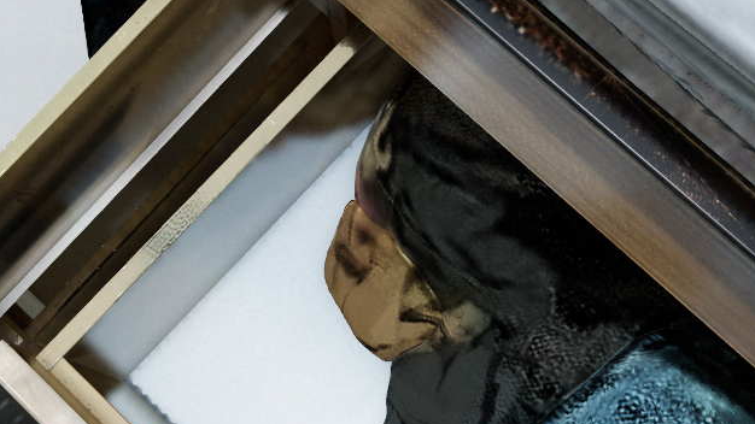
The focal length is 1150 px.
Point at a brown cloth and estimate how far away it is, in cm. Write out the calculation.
Position in the image: (401, 292)
Edges: (334, 235), (419, 345)
Apparent size = √((419 − 334)² + (345 − 235)²) = 139 px
Physical size ≈ 10.0 cm
Distance from the camera = focal length × physical size / apparent size = 1150 × 10.0 / 139 = 82.7 cm
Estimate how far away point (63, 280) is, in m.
1.111
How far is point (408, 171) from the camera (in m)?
0.769
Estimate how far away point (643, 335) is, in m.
0.715
